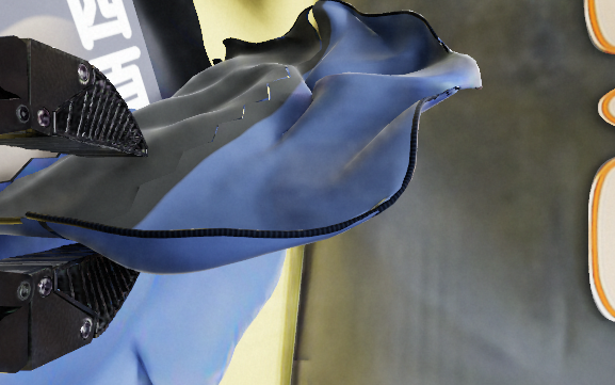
Which object has the greater depth, point (610, 273) or point (433, 10)?
(1) point (610, 273)
(2) point (433, 10)
Answer:
2
Say how far point (612, 330) is from point (255, 133).
(1) 12cm
(2) 27cm
(3) 42cm
(4) 18cm
Answer:
3
In this picture, how far from the camera is point (255, 133)?
(1) 22cm
(2) 10cm
Answer:
1
Depth to point (612, 330), please.
(1) 65cm
(2) 46cm
Answer:
2
